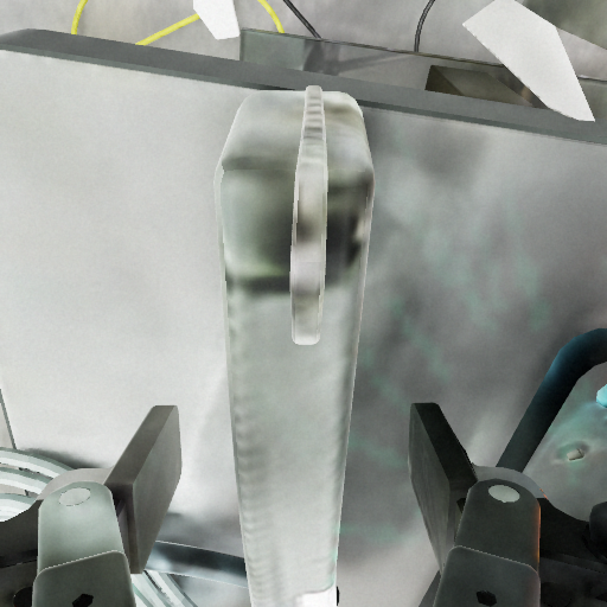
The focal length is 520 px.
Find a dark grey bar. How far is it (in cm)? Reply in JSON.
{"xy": [283, 149], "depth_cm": 7.6}
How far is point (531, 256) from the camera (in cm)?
12.7
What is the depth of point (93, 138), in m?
0.110
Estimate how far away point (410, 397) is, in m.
0.155
